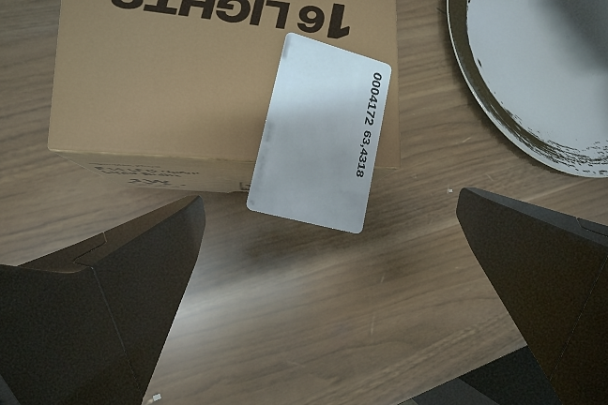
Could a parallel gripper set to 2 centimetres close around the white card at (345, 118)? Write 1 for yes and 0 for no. 0
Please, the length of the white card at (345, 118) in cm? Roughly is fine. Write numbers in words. Nine centimetres.
